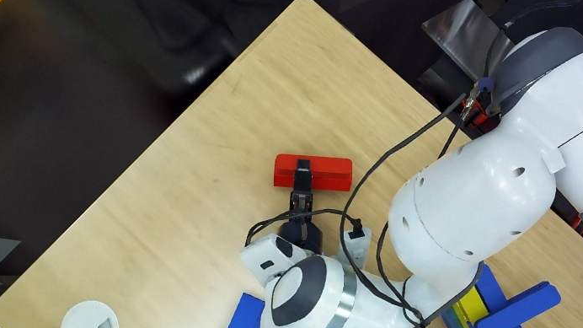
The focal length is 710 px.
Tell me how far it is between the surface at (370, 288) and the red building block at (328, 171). 35.5 centimetres
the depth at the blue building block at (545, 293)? 97.3 centimetres
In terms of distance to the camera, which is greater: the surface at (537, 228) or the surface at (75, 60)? the surface at (75, 60)
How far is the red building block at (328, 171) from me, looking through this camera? 113.6 centimetres
